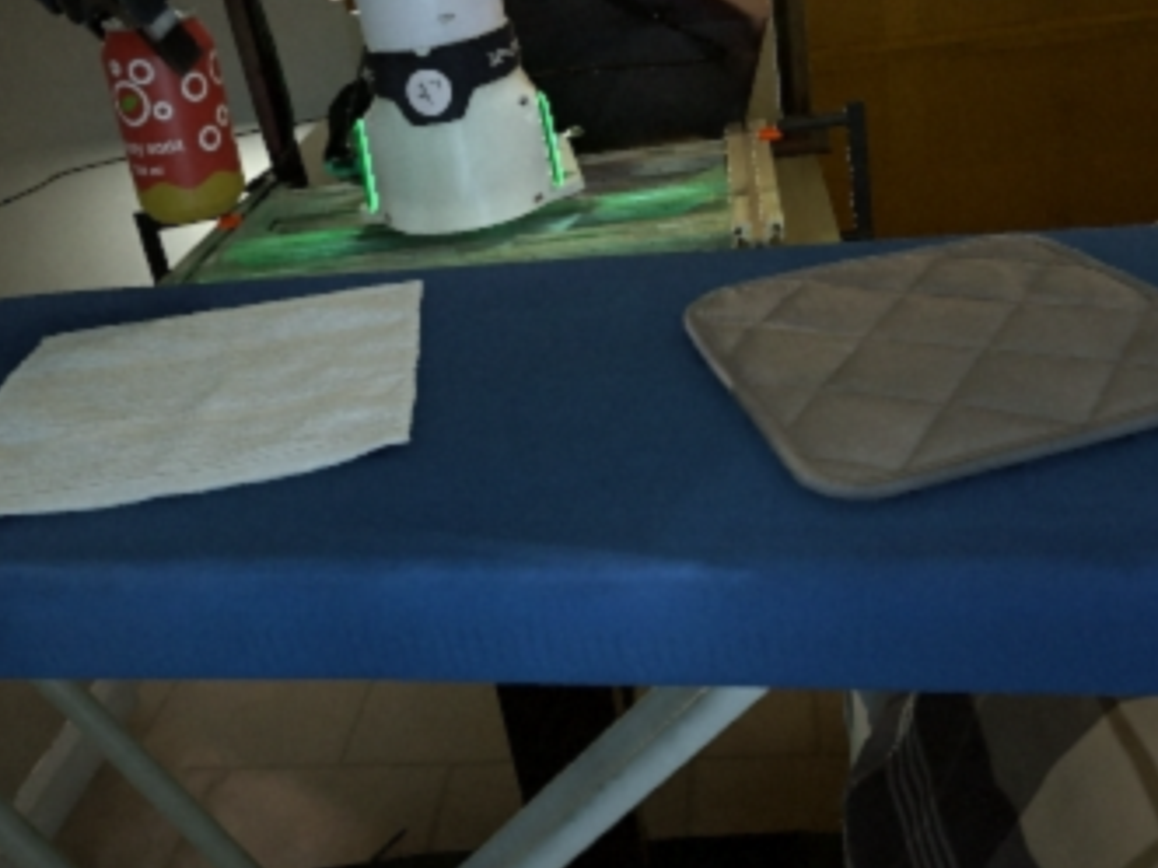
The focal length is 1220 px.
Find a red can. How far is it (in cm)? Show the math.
Location: (162, 159)
Edges: (119, 128), (227, 103)
Span in pixels = √((227 - 119)² + (128 - 103)²) = 111 px
Real span ≈ 6.2 cm
Distance = focal length · real span / span in pixels = 1220 · 6.2 / 111 = 68.1 cm
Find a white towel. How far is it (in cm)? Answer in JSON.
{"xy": [330, 383], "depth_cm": 61.8}
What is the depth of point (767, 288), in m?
0.634
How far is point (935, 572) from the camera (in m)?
0.418
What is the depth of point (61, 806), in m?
1.623
